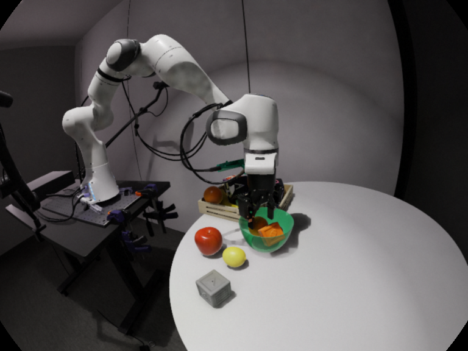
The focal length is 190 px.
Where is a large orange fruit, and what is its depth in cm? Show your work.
Pixel: (211, 196)
Edge pixels: (203, 195), (222, 195)
Span in the image = 222 − 203 = 19 px
Actual span ≈ 7.1 cm
Distance = focal length × actual span ÷ span in the image = 190 × 7.1 ÷ 19 = 71.0 cm
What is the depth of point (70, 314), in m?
0.730
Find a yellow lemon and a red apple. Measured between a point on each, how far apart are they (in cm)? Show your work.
Yellow lemon: at (231, 258), depth ≈ 42.8 cm
Red apple: at (203, 237), depth ≈ 46.9 cm
Gap across the image ≈ 8.5 cm
Depth gap = 46.9 − 42.8 = 4.1 cm
Total distance = √(gap across the image² + depth gap²) = √(8.5² + 4.1²) = 9.4 cm
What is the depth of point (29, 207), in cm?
28.1
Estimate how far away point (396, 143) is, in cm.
83.2
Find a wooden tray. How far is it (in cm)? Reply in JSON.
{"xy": [212, 207], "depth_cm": 68.6}
